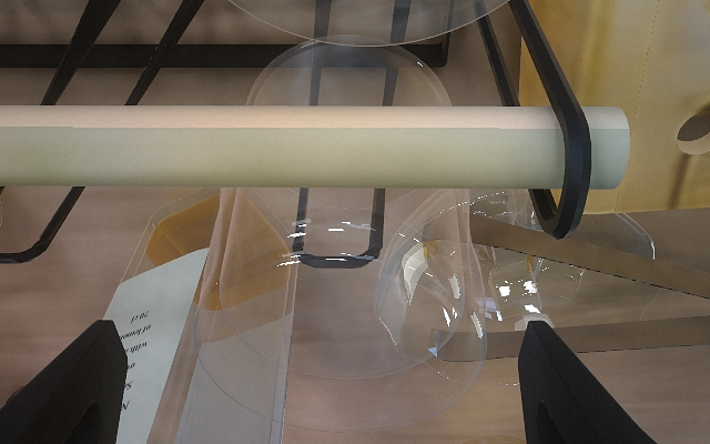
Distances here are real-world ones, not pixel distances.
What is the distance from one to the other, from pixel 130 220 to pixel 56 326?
4.29 inches

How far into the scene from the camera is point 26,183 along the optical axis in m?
0.10

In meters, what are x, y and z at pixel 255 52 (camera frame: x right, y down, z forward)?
(-0.041, -0.070, 0.269)

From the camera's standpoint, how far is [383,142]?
0.314 feet

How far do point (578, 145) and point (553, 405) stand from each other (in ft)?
0.15

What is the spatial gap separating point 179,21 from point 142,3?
1.85 inches

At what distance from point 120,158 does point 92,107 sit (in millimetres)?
10

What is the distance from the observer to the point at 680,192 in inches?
9.03

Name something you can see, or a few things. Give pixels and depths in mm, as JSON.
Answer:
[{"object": "black wire glass rack", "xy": [571, 134], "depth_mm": 89}]

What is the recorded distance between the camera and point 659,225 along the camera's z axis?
333mm

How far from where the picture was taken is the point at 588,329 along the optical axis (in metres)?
0.31

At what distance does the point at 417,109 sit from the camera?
9.8 cm

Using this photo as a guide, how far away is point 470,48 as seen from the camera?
10.74 inches

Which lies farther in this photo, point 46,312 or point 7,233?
point 46,312

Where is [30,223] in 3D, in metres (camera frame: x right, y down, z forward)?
(-0.173, 0.001, 0.343)

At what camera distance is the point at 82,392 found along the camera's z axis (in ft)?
0.36

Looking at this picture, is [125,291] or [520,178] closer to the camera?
[520,178]

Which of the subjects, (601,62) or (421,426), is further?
(421,426)
